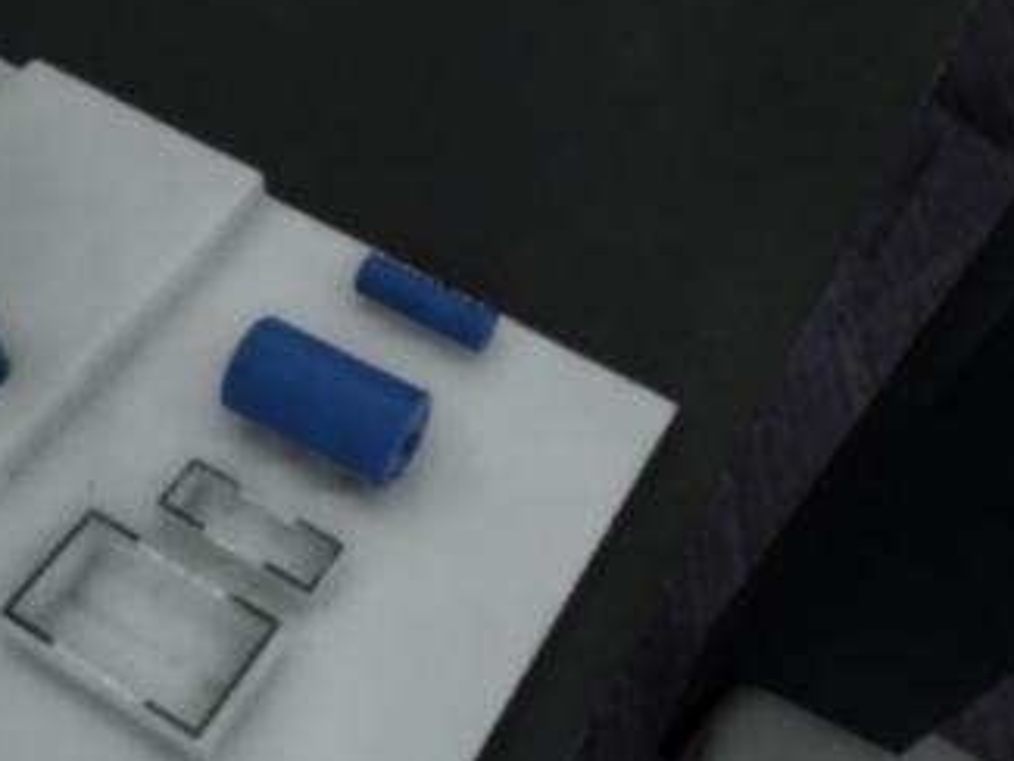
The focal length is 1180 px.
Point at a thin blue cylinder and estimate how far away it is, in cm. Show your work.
Location: (372, 282)
Edges: (359, 269), (492, 335)
Apparent size = √((492 − 359)² + (335 − 269)²) = 148 px
True size ≈ 5.1 cm
Distance from the camera = focal length × true size ÷ apparent size = 1180 × 5.1 ÷ 148 = 40.7 cm
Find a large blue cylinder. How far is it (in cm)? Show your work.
Location: (266, 366)
Edges: (234, 355), (417, 447)
Apparent size = √((417 − 234)² + (447 − 355)²) = 205 px
True size ≈ 6.2 cm
Distance from the camera = focal length × true size ÷ apparent size = 1180 × 6.2 ÷ 205 = 35.7 cm
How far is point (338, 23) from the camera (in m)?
0.501
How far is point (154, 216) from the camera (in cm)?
40.8
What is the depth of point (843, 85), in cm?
50.4
